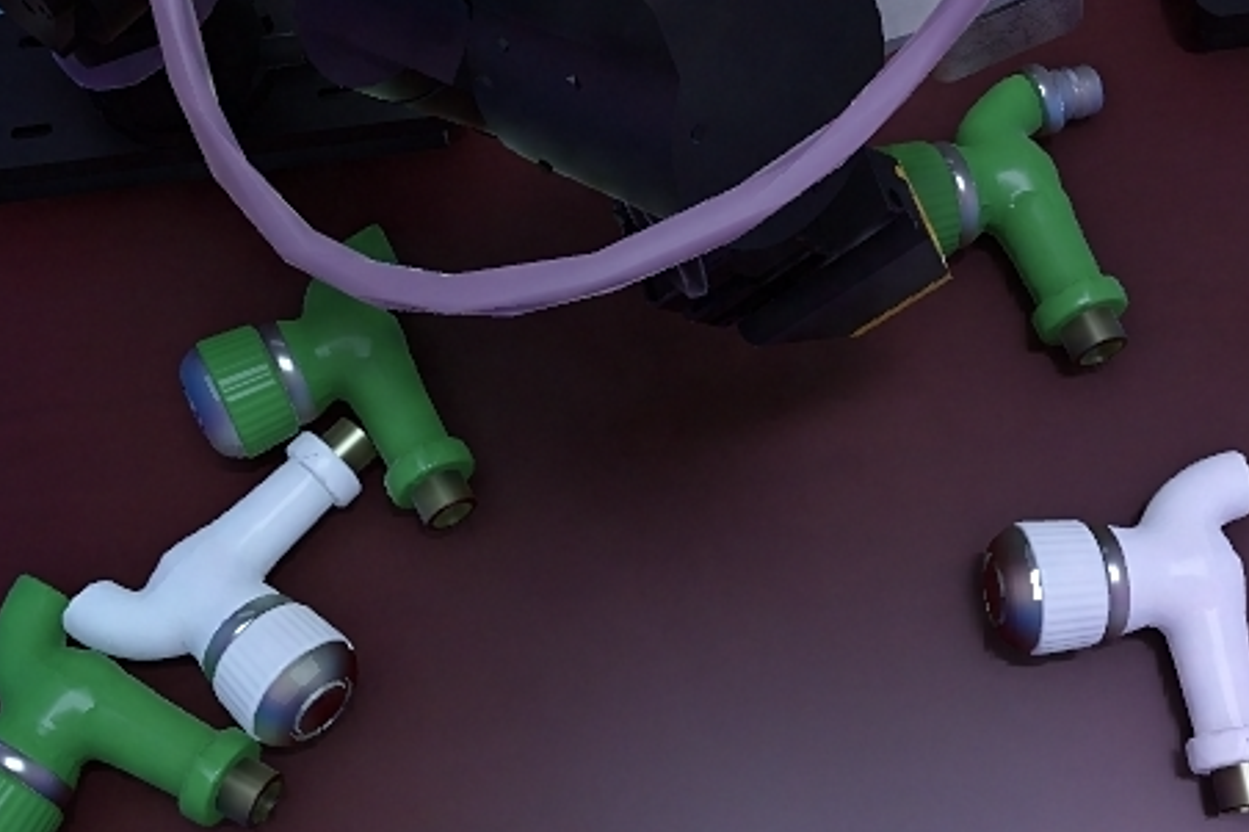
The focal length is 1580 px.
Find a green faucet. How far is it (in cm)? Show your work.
Position in the image: (1084, 322)
Edges: (959, 126), (1087, 367)
Apparent span = sqrt((1087 - 959)^2 + (367 - 126)^2) = 273 px
Real span ≈ 9.4 cm
Distance from the camera = focal length * real span / apparent span = 1580 * 9.4 / 273 = 54.4 cm
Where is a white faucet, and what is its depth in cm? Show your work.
Position in the image: (192, 612)
Edges: (210, 525), (342, 709)
Apparent span = sqrt((342 - 210)^2 + (709 - 525)^2) = 226 px
Real span ≈ 7.2 cm
Distance from the camera = focal length * real span / apparent span = 1580 * 7.2 / 226 = 50.3 cm
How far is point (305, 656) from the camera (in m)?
0.461
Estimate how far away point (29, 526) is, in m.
0.525
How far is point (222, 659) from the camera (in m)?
0.465
